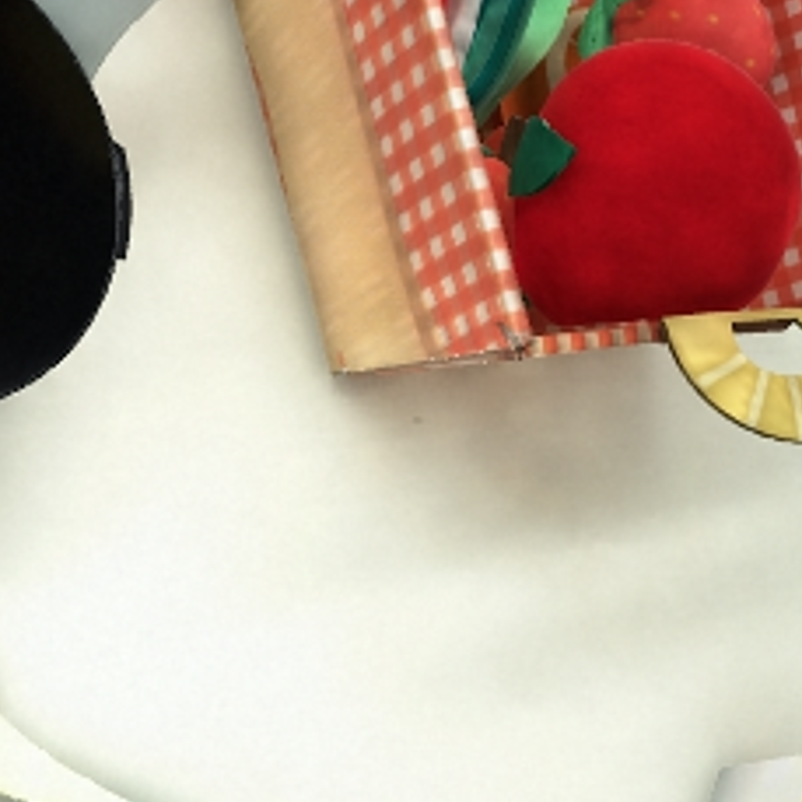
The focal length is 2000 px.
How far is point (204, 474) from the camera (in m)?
0.556
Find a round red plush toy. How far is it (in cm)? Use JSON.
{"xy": [695, 162], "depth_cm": 52.5}
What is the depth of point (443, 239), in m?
0.515
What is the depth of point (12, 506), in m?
0.521
